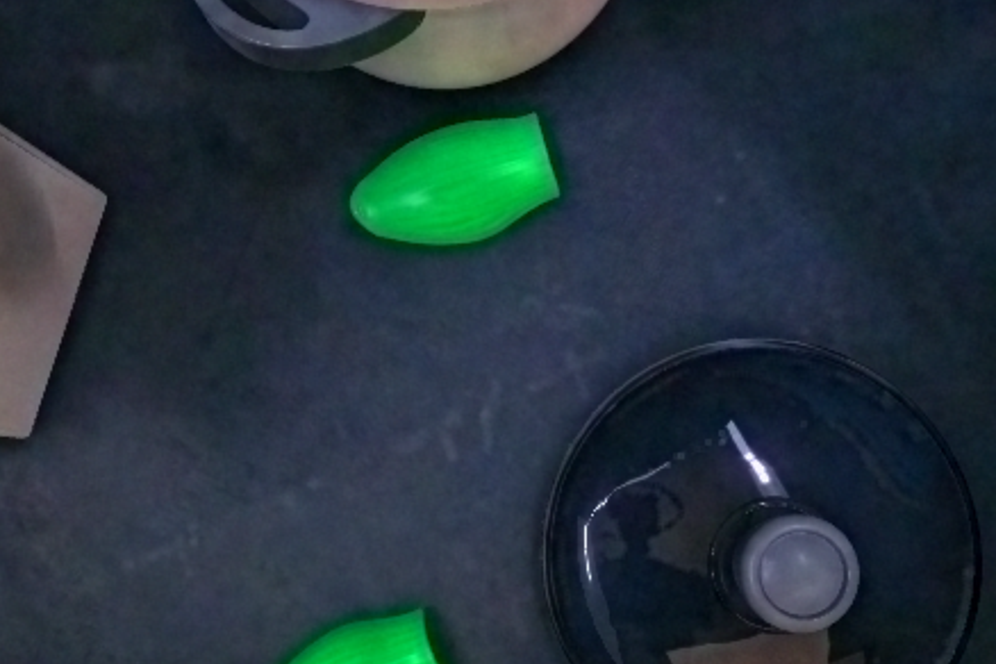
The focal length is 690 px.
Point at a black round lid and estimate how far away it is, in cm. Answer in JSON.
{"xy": [740, 558], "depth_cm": 16.0}
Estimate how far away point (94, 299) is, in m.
0.20
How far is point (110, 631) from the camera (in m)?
0.20
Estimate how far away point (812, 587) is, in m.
0.16
